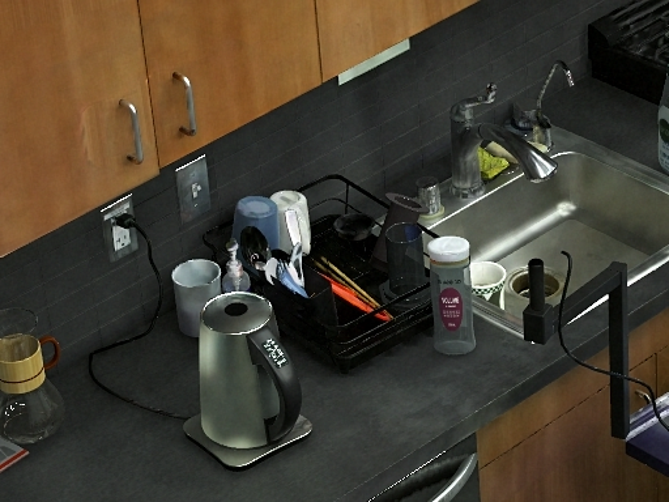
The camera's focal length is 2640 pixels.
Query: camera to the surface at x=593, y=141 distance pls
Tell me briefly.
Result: About 16.5 ft from the camera.
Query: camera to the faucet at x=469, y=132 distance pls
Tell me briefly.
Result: About 15.7 ft from the camera.
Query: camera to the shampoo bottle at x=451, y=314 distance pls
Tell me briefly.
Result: About 14.5 ft from the camera.
